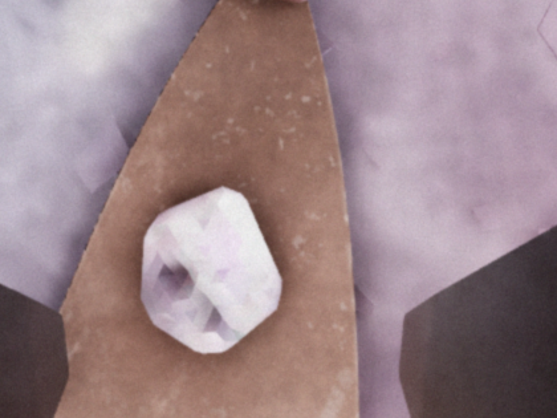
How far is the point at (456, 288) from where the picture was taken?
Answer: Roughly 0.080 metres from the viewpoint.
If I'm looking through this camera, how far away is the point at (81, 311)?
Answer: The camera is 0.130 metres from the point at (81, 311).
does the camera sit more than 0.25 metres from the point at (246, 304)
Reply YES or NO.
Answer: NO
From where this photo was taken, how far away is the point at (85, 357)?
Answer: 0.131 metres, roughly.
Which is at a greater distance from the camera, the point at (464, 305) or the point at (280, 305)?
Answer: I think the point at (280, 305).
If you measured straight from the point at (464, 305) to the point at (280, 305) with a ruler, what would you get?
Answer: Looks like 0.058 metres.
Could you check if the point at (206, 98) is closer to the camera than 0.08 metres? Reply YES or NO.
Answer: NO
